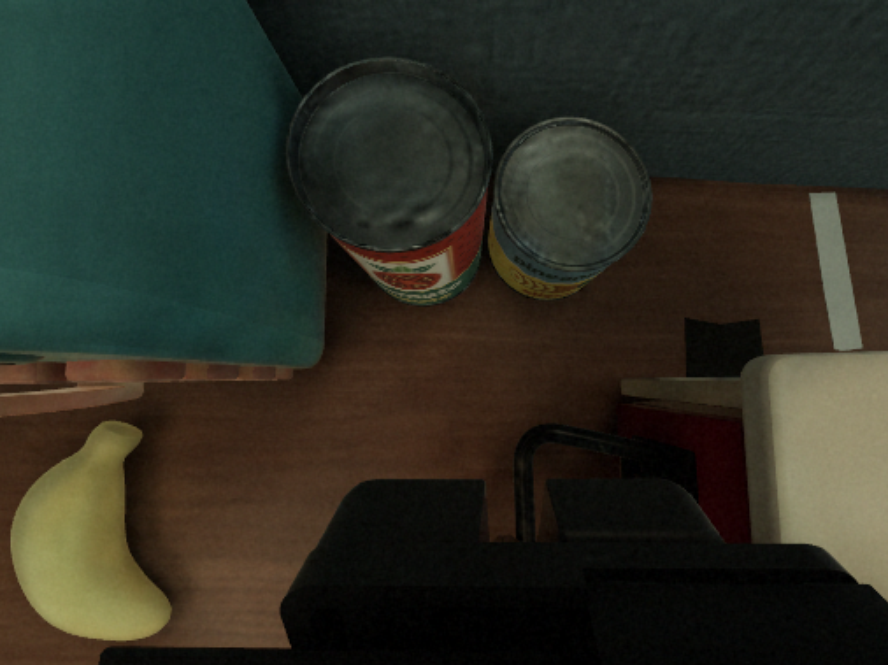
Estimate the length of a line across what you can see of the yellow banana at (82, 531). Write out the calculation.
True size ≈ 7.8 cm
Edge pixels: (70, 456), (101, 638)
Size in pixels = √((101 - 70)² + (638 - 456)²) = 185 px
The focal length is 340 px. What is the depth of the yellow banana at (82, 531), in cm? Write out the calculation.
Depth = focal length × true size / size in pixels = 340 × 7.8 / 185 = 14.3 cm
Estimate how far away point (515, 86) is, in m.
0.139
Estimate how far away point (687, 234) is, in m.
0.195
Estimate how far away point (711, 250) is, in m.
0.195
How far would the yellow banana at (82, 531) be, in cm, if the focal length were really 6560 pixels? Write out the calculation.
Depth = focal length × true size / size in pixels = 6560 × 7.8 / 185 = 276.6 cm
